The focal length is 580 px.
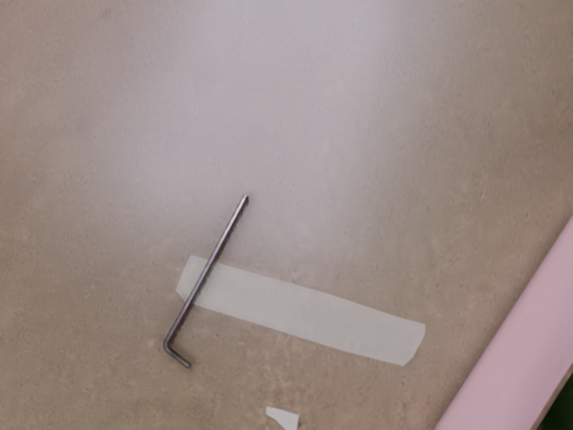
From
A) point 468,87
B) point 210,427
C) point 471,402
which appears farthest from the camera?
point 468,87

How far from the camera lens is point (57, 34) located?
0.330 metres

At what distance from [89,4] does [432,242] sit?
0.234 meters

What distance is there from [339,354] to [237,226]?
0.083 metres

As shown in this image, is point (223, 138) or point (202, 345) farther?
point (223, 138)

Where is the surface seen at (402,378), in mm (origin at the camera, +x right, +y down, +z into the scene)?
(56, 79, 282)

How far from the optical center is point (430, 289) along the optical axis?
0.947 ft

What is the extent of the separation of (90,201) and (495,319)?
0.712 ft

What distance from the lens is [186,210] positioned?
305 mm

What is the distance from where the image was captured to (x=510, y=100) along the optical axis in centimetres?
30.4

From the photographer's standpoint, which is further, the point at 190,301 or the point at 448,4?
the point at 448,4

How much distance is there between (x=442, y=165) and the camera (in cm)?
30.0

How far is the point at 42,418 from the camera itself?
0.950 ft

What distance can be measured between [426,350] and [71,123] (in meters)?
0.223

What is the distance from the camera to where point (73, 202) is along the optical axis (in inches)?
12.21

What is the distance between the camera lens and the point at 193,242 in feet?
0.989

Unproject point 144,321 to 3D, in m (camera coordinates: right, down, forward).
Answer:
(-0.072, 0.054, 0.295)
